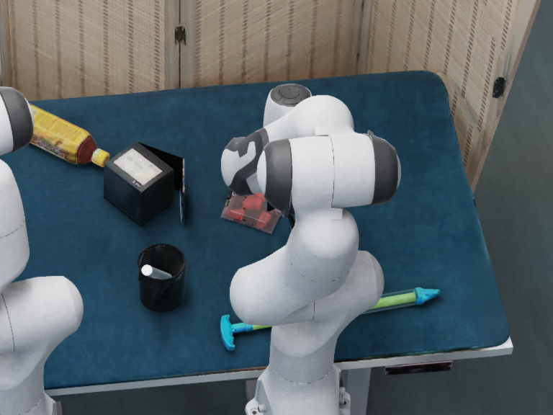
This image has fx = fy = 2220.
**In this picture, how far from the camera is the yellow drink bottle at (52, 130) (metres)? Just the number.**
4.3

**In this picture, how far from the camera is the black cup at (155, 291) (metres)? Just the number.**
4.0

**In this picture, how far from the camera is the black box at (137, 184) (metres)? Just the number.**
4.1

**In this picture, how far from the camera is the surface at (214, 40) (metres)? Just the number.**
4.5

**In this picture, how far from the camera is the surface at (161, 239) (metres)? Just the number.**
4.2

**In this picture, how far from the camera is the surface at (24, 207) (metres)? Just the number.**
4.2

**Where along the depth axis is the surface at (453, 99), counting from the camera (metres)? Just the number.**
4.6

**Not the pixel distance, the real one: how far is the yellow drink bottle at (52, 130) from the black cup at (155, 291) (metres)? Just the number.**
0.4

